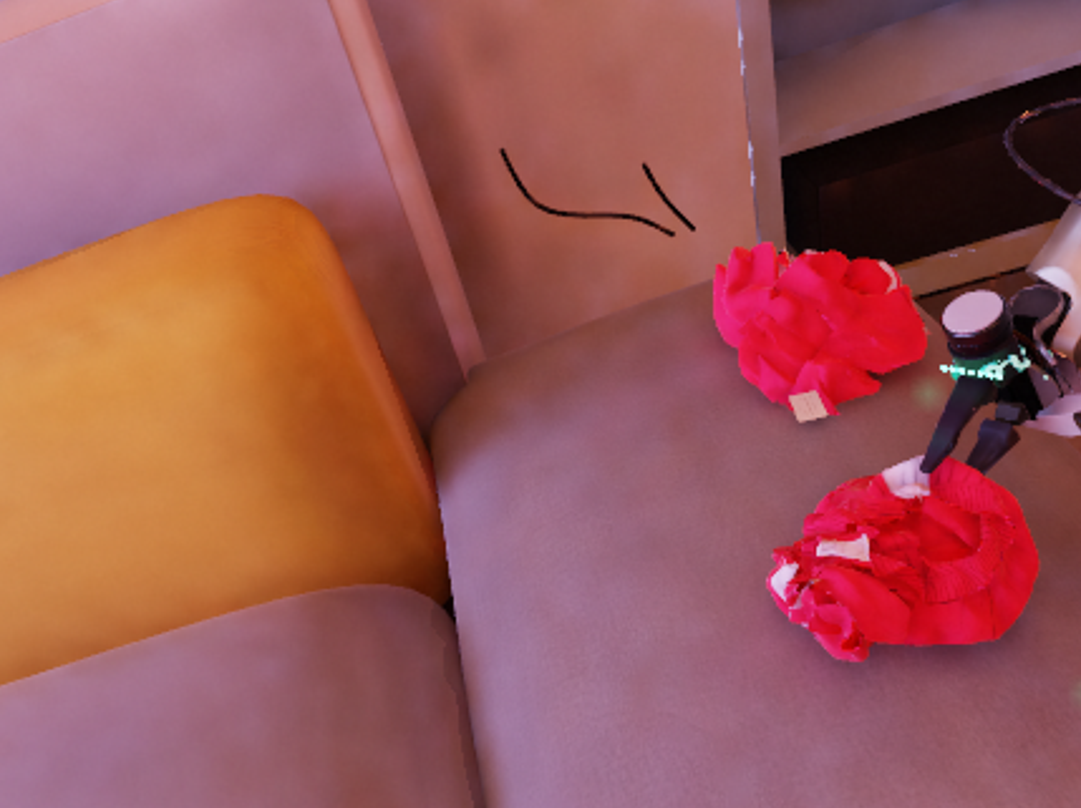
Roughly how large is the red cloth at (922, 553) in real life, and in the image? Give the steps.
Actual span ~ 18.0 cm
Endpoints: (766, 579), (1030, 536)
Apparent span = sqrt((1030 - 766)**2 + (579 - 536)**2) = 267 px
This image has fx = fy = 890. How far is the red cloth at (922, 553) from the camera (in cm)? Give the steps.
Depth = focal length * actual span / apparent span = 890 * 18.0 / 267 = 60.0 cm
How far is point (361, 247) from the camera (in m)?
1.013
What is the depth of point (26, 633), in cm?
109.7
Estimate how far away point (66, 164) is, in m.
0.938
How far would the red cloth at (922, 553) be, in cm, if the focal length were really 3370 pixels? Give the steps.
Depth = focal length * actual span / apparent span = 3370 * 18.0 / 267 = 227.2 cm
